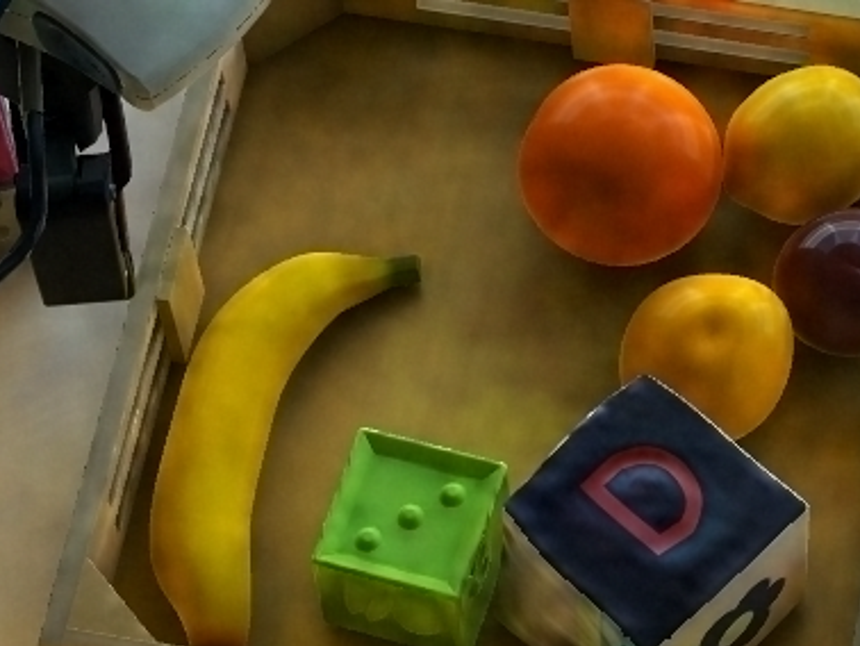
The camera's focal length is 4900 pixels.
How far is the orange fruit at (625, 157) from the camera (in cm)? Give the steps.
Actual size ≈ 7.2 cm
Endpoints: (576, 256), (666, 76)
Size in the image = √((666 − 576)² + (256 − 76)²) = 201 px
Depth = focal length × actual size / size in the image = 4900 × 7.2 / 201 = 175.5 cm
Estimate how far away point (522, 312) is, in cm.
177.0
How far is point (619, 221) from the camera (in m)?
1.726
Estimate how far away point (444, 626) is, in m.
1.699
